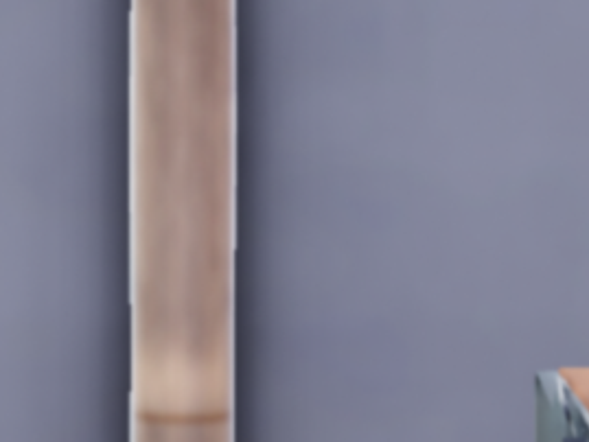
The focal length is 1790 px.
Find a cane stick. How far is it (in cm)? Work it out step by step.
Location: (198, 307)
Endpoints: (131, 41), (234, 41)
Size in pixels = 234 - 131 = 103 px
True size: about 1.9 cm
Depth = focal length * true size / size in pixels = 1790 * 1.9 / 103 = 33.0 cm
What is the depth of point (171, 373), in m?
0.340
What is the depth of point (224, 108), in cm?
34.0
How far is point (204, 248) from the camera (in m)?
0.339
